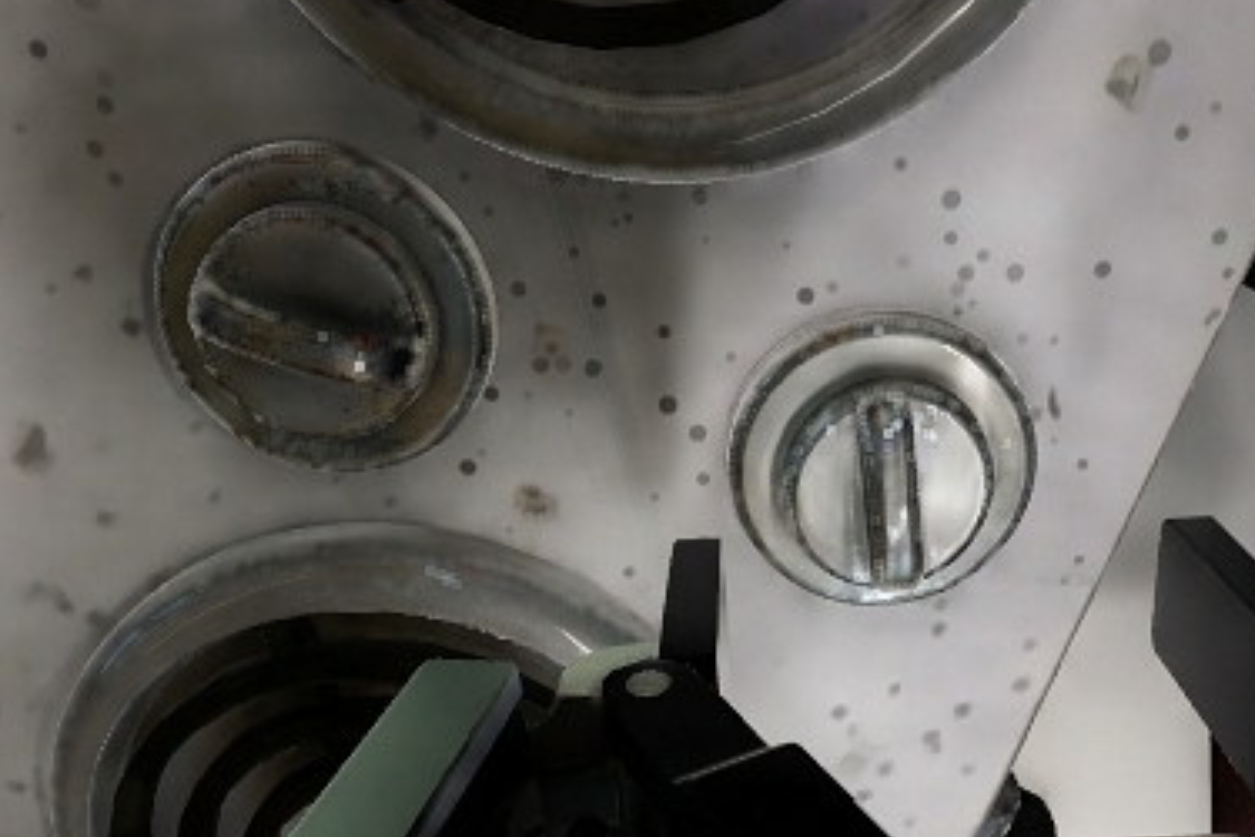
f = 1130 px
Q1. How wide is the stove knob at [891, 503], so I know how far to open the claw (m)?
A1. 0.036 meters

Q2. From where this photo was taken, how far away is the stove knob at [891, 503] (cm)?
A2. 17.8 centimeters

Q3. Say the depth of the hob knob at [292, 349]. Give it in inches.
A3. 6.5 inches

